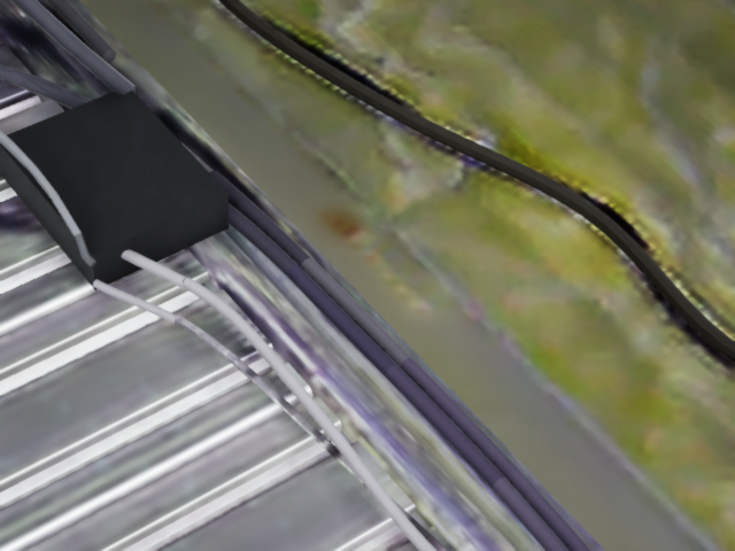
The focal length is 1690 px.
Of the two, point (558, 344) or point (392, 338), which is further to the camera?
point (558, 344)

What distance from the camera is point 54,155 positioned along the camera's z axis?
60.7 centimetres

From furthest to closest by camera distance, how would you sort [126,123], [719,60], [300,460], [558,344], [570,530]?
[719,60], [558,344], [126,123], [300,460], [570,530]

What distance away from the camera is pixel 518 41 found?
2.793ft

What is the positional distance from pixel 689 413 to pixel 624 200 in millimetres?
125

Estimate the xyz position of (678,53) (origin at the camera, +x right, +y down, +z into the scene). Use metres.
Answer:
(0.157, -0.112, 0.852)

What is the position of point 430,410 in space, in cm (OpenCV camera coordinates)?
(2.0, 4.4, 55.2)

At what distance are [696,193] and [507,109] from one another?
0.330 ft

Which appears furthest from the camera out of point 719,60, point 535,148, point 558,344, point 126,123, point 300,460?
point 719,60

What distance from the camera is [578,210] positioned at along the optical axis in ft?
2.509

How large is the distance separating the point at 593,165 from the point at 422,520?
11.84 inches

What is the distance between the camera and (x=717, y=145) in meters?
0.807

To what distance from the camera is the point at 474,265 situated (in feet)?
2.439

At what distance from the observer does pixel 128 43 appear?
833 millimetres

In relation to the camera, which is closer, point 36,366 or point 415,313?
point 36,366

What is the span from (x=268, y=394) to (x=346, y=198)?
0.742 ft

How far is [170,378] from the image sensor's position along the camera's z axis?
0.563 metres

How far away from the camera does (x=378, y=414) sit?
0.557 meters

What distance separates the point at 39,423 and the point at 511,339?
23.8 centimetres

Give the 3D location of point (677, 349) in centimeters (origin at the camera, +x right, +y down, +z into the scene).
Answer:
(13.2, 3.1, 71.7)

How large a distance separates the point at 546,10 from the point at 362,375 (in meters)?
0.347

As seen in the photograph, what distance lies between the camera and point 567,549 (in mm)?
519
